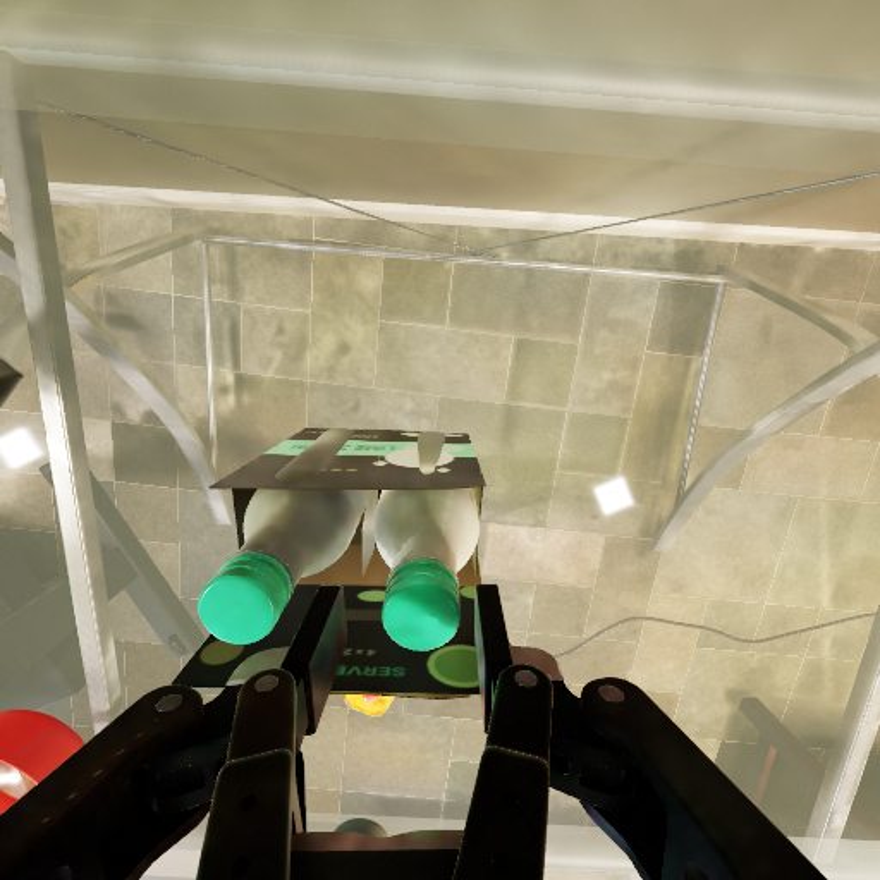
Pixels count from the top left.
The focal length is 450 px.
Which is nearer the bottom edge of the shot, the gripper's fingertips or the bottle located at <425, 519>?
The gripper's fingertips
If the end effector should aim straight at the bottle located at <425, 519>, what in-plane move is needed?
4 mm to the right / 16 mm up
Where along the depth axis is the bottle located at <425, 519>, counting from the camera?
179 mm
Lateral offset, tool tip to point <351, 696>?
55 mm to the left
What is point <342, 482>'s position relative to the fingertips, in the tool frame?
32 mm to the left / 26 mm up / 53 mm forward
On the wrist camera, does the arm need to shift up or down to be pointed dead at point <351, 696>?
Down
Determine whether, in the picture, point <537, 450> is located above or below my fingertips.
Above
